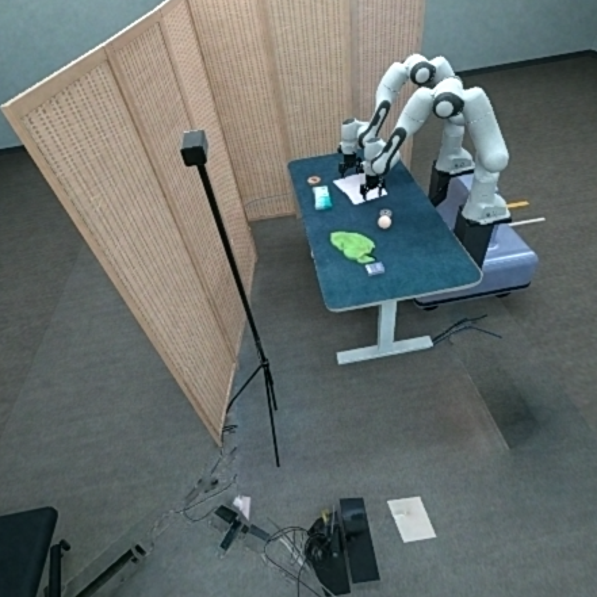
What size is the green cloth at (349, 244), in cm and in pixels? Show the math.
Real size ≈ 22.8 cm
Edge pixels: (330, 237), (371, 253)
Apparent size = sqrt((371 - 330)^2 + (253 - 237)^2) = 44 px
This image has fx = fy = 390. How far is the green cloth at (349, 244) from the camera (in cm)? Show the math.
Distance from the camera = focal length * real size / apparent size = 390 * 22.8 / 44 = 202.1 cm
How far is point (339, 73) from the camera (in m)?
2.62
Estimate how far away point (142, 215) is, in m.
1.32
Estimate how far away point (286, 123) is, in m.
2.80
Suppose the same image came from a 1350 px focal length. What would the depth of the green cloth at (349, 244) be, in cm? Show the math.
Distance from the camera = focal length * real size / apparent size = 1350 * 22.8 / 44 = 699.5 cm
